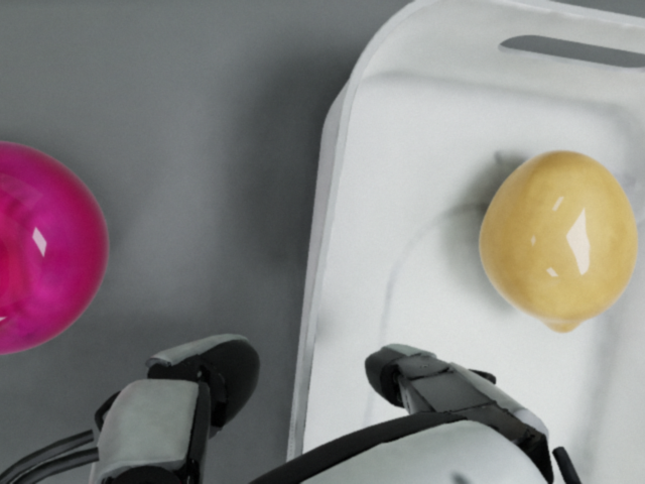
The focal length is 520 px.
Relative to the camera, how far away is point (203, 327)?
25.4 centimetres

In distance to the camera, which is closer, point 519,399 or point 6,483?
point 6,483

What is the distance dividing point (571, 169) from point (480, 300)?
0.086 metres

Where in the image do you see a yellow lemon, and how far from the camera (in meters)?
(540, 239), 0.224 meters

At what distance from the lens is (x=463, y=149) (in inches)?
10.48

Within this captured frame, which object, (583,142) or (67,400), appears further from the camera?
(583,142)

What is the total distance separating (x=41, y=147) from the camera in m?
0.225

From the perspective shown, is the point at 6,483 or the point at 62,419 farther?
the point at 62,419

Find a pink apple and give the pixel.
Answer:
(44,250)

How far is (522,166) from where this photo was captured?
0.809ft

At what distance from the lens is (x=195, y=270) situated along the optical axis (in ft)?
0.817

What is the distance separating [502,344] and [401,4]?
0.608ft

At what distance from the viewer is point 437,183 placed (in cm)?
26.6

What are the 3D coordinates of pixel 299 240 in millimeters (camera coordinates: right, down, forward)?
(-11, -1, 258)

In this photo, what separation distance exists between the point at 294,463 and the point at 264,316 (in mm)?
152

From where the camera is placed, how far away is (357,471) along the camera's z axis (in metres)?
0.099

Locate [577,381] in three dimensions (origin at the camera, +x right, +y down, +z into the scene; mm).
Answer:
(147, 81, 305)

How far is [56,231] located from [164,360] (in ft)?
0.188

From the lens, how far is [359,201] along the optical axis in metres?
0.259
